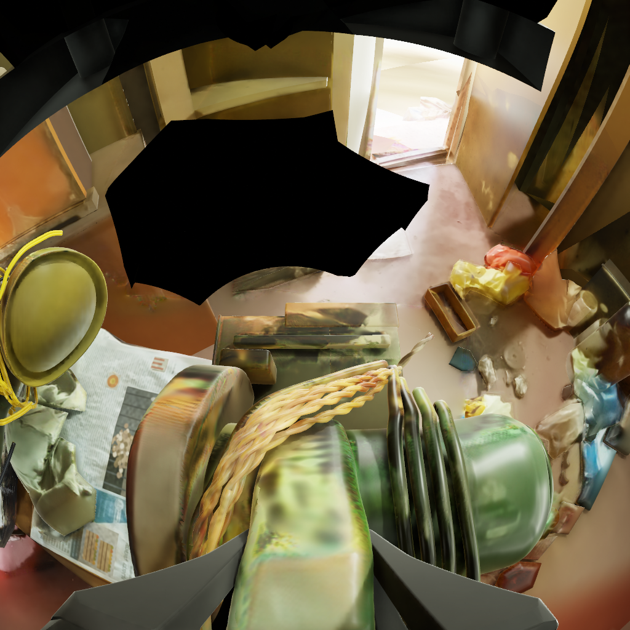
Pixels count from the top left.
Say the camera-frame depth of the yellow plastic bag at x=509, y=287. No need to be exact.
The yellow plastic bag at x=509, y=287 sits about 137 centimetres away.
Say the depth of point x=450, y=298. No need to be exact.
Point x=450, y=298 sits about 141 centimetres away.
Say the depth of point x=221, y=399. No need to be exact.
Point x=221, y=399 sits about 18 centimetres away.
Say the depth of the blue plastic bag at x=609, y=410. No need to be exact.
The blue plastic bag at x=609, y=410 sits about 102 centimetres away.
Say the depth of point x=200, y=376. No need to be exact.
Point x=200, y=376 sits about 18 centimetres away.
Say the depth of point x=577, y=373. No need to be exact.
Point x=577, y=373 sits about 116 centimetres away.
